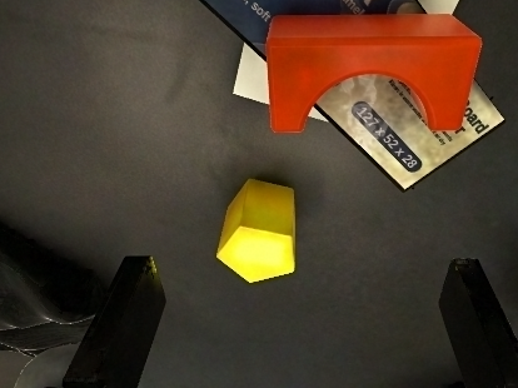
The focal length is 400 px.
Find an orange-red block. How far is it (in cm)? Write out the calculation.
Pixel: (307, 51)
Edge pixels: (267, 73), (475, 72)
Size in the image = √((475 - 267)² + (73 - 72)²) = 208 px
Physical size ≈ 6.0 cm
Distance = focal length · physical size / size in the image = 400 · 6.0 / 208 = 11.5 cm
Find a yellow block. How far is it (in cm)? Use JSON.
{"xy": [249, 232], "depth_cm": 19.1}
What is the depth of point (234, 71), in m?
0.186
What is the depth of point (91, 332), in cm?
9.2
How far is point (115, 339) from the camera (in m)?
0.092
